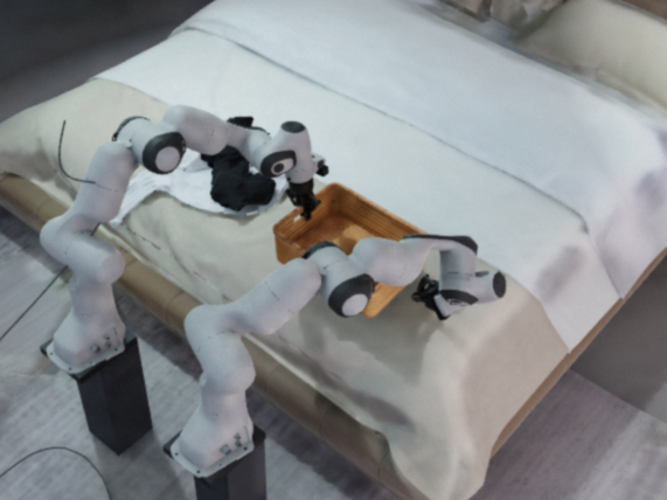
Not the pixel distance, the real one: how far is the spot at 421,462 from the spot at 505,189? Measure in m. -> about 1.02 m
Which is closer to the camera if you compare the spot at 631,148 and the spot at 421,462? -> the spot at 421,462
The spot at 111,238 is how far from the camera? Measure in m. -> about 3.34 m
Seen from the camera, which is farther off, the spot at 183,115 or the spot at 147,262? -> the spot at 147,262
nearer the camera? the spot at 352,428 or the spot at 505,189 -> the spot at 352,428
